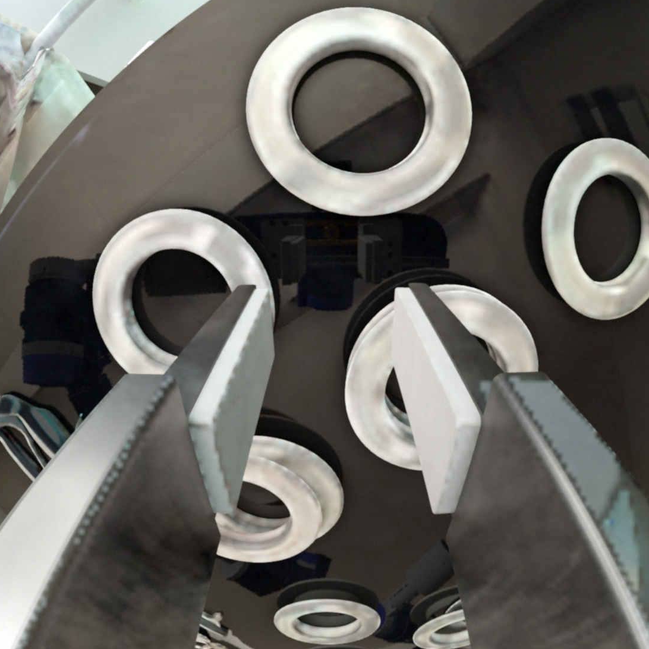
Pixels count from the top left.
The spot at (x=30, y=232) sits 118 mm from the camera.
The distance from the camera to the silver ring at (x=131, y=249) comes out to 111 mm.
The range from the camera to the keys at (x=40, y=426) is 146 mm.
